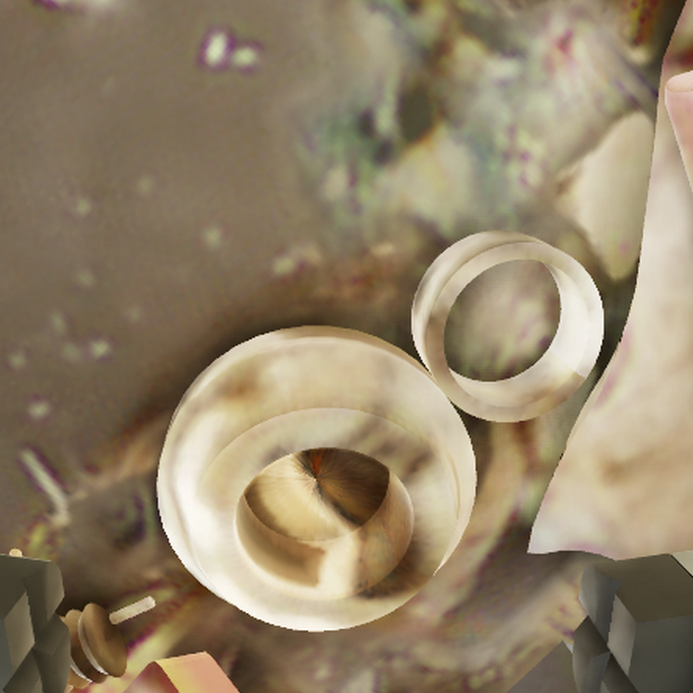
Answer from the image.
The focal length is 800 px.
Between the hollow round collar seen at <287, 504> and pixel <0, 653>, the nearer to the camera turns out to be pixel <0, 653>.
The distance between the camera and pixel <571, 341> comes out to 127 mm.
The camera sees pixel <557, 354> at a depth of 130 mm.
Measured from the camera, the cream ring seen at <578, 324> is 125 mm away.
From the viewpoint of this photo, pixel <326, 484> is 130 mm away.
Pixel <271, 534> sits 130 mm from the camera.
The vector from the hollow round collar seen at <287, 504> to the cream ring seen at <578, 324> has a length of 55 mm.
